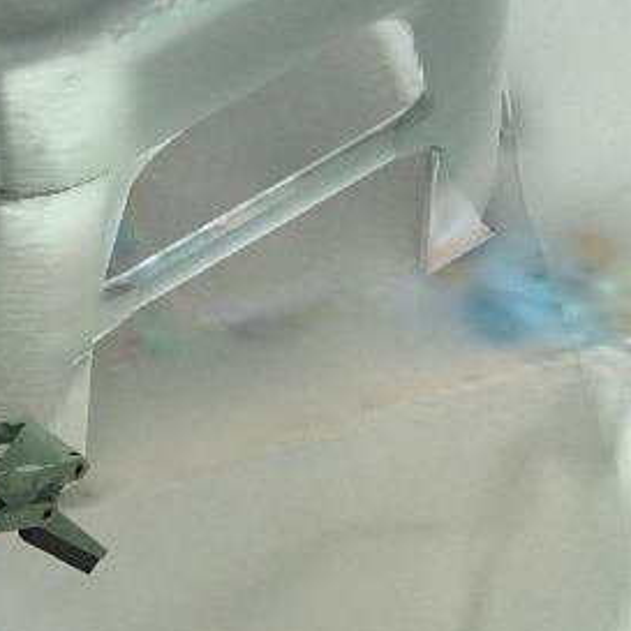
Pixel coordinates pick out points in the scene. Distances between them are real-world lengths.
The point at [449, 114] lies at a distance from the point at [28, 105] of about 328 millimeters.
In the comparison between the point at [387, 142] and the point at [28, 105], the closer to the camera is the point at [28, 105].
Checking the point at [77, 546] against the point at [449, 114], the one with less depth is the point at [77, 546].
A straight line from the point at [387, 142] to the point at [211, 107] would be 188 millimeters long.
The camera is separated from the point at [329, 38] by 1191 millimeters.
Looking through the camera, the point at [211, 107] is about 1181 millimeters away.
